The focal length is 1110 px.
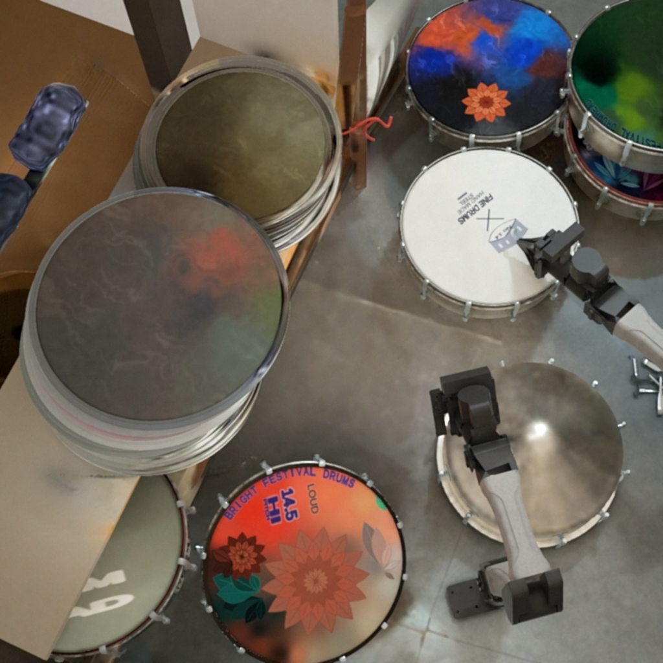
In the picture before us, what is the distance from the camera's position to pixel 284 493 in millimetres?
2131

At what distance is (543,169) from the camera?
242.4cm

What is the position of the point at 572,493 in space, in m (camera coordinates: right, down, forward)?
(0.481, 0.322, 2.207)

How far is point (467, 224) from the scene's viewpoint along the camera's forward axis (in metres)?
2.37

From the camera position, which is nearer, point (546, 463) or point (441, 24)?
point (546, 463)

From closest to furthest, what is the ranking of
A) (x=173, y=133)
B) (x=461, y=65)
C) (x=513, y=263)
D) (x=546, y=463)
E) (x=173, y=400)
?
1. (x=173, y=400)
2. (x=173, y=133)
3. (x=546, y=463)
4. (x=513, y=263)
5. (x=461, y=65)

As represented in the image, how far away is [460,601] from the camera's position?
7.414 feet

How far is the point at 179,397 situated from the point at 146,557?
0.35m

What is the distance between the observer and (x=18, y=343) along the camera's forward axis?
2.29 meters

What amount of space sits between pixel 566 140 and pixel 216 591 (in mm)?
1229

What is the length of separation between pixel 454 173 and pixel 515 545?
2.966ft

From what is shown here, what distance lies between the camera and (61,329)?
1.85 metres

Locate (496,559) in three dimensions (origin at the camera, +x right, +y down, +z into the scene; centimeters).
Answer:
(32.3, 44.8, 216.9)

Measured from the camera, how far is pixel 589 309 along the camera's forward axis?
215.3 centimetres

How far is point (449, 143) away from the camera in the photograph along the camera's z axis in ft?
8.26

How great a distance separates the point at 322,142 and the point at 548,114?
64.0 cm

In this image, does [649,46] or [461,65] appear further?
[461,65]
